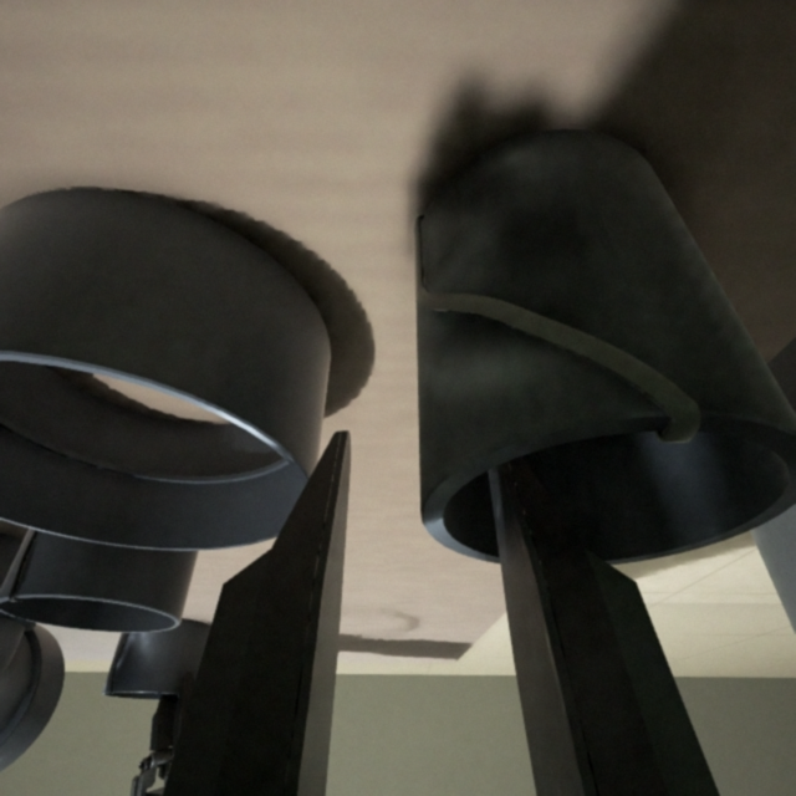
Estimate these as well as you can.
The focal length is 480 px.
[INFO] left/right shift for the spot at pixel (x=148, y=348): 51 mm to the left
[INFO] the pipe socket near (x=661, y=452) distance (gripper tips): 55 mm
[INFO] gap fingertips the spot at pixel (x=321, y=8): 78 mm
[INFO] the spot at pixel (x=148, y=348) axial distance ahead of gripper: 11 mm
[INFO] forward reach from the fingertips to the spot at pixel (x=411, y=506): 90 mm
